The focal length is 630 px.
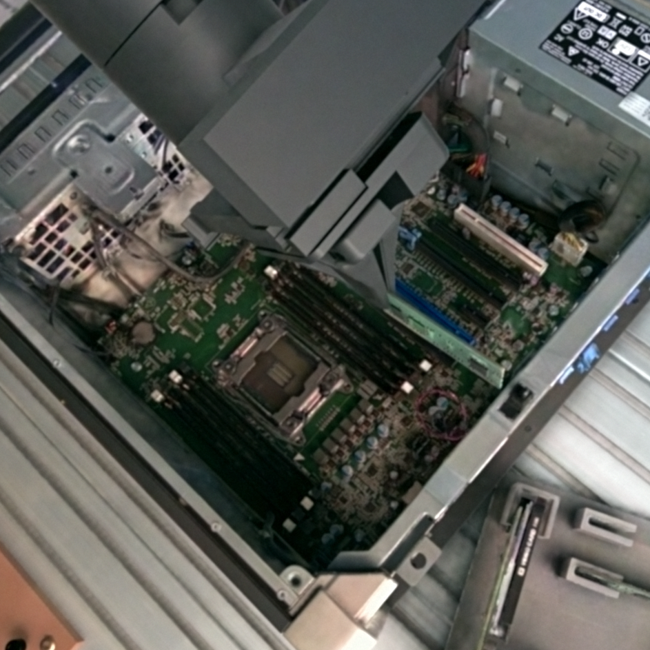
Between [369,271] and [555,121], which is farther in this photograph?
[555,121]

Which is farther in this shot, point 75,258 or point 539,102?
point 75,258

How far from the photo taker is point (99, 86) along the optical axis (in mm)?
523

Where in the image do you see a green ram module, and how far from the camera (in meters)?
[473,358], 0.287 meters

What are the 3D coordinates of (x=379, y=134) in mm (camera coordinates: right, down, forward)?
(17, -60, 203)

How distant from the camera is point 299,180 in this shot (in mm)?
137

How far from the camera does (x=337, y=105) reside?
0.137 m

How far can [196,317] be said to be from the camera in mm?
538

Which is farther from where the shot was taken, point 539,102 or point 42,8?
point 539,102

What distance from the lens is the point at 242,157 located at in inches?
5.14

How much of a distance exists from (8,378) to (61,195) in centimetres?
18.4

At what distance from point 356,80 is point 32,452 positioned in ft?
1.719

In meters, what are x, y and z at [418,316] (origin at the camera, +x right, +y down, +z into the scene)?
(0.043, -0.004, 0.293)

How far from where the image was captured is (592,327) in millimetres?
335

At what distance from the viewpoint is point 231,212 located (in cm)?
21.2

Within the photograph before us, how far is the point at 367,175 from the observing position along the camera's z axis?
0.651 ft

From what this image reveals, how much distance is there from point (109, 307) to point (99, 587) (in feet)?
0.769

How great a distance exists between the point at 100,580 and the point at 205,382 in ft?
0.589
